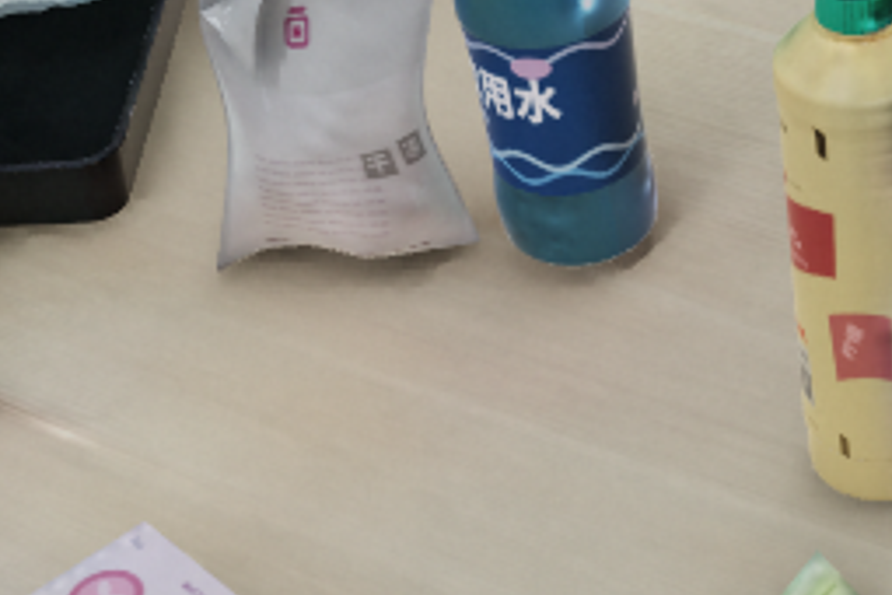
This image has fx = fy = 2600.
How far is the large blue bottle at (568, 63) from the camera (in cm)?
108.2
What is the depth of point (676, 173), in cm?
117.2
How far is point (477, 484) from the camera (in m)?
1.018
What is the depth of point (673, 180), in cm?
116.8
